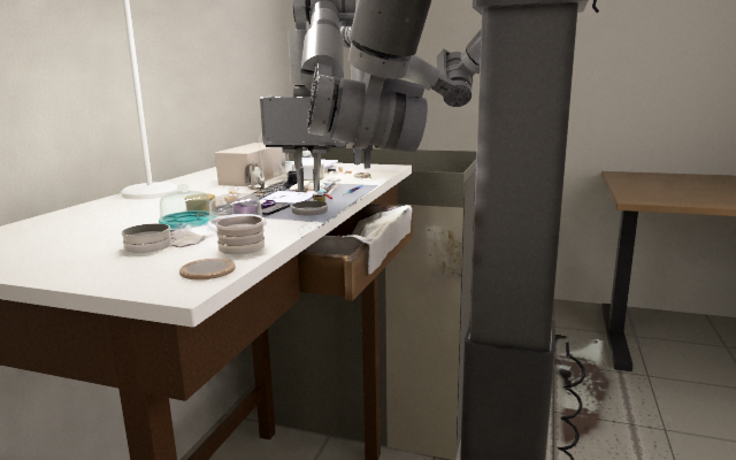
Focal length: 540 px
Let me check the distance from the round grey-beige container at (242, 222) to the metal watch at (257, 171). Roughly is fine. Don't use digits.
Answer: forty centimetres
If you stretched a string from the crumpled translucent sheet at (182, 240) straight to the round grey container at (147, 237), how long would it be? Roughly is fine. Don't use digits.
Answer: five centimetres
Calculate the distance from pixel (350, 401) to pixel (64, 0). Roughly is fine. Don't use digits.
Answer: one hundred forty-one centimetres
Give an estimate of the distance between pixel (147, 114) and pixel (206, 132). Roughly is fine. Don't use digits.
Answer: twenty-eight centimetres
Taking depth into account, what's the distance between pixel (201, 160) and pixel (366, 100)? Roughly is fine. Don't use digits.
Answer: one hundred twenty-seven centimetres
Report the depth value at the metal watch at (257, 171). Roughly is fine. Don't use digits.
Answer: one hundred twenty centimetres
